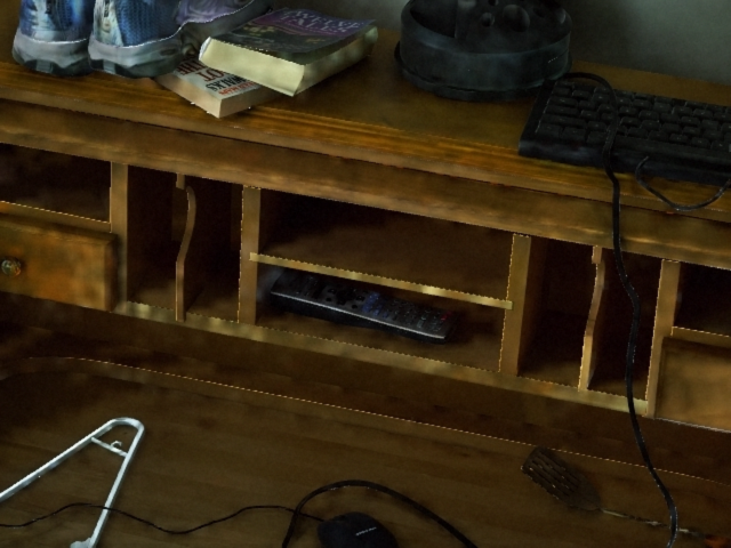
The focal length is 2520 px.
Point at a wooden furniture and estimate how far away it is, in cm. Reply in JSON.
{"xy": [468, 206], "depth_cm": 234.3}
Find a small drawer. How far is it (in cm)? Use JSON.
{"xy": [38, 273], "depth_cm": 256.0}
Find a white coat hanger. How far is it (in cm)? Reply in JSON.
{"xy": [110, 504], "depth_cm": 252.2}
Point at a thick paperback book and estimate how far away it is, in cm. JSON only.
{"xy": [279, 53], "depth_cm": 236.3}
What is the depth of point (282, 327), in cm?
254.0
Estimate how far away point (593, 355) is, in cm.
246.3
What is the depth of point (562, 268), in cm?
257.0
